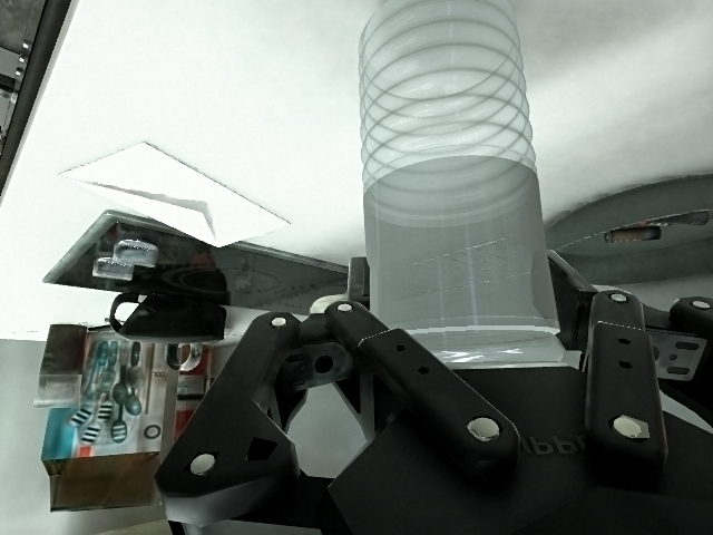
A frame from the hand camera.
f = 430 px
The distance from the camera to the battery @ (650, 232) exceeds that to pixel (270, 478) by 36.3 centimetres.
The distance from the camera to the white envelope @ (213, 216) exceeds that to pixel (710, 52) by 17.1 centimetres.
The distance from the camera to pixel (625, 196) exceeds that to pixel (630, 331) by 26.2 centimetres.
